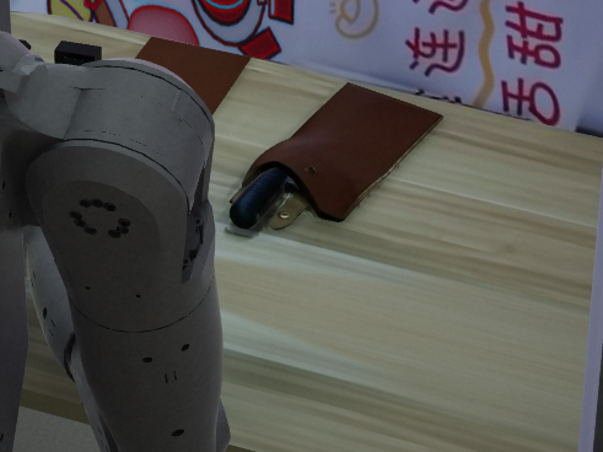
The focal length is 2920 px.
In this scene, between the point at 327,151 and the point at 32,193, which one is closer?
the point at 32,193

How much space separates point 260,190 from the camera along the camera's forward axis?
290.7cm

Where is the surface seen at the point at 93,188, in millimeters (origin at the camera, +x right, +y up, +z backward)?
(-145, 26, -2036)

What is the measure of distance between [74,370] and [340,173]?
53.9 cm

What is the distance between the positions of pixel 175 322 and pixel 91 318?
0.063 metres

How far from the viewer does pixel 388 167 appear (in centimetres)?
298.8

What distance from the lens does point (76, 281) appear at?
7.003ft

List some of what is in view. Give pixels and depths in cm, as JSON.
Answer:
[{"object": "cleaver", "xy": [245, 215], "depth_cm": 289.1}, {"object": "brown leather blade guard", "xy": [330, 157], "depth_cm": 297.6}]

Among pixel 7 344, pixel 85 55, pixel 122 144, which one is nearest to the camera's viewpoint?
pixel 122 144

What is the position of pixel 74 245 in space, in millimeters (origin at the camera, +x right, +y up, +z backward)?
(-164, -14, -2097)

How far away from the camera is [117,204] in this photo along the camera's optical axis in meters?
2.045

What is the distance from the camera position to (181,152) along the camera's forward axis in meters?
2.056

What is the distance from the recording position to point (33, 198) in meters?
2.078

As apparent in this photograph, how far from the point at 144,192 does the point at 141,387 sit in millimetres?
247

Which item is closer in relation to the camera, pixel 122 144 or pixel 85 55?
pixel 122 144

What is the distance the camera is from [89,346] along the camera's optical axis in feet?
7.280

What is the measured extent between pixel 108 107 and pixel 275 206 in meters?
0.895

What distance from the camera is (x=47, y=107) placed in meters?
2.053
